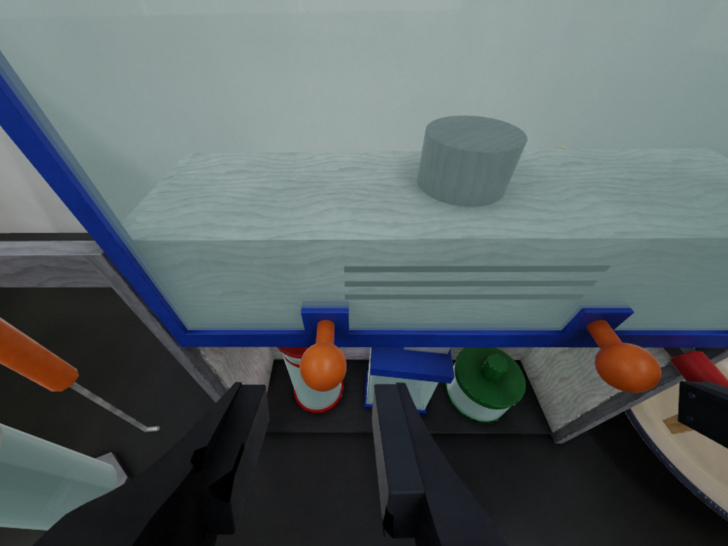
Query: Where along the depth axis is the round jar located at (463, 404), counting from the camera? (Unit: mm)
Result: Looks like 315 mm.
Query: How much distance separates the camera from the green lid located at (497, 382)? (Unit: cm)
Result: 30.2 cm or so.
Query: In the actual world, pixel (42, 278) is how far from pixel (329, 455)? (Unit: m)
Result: About 0.280 m apart.
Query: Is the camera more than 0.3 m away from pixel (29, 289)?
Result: yes
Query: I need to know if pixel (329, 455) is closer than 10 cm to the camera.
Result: no
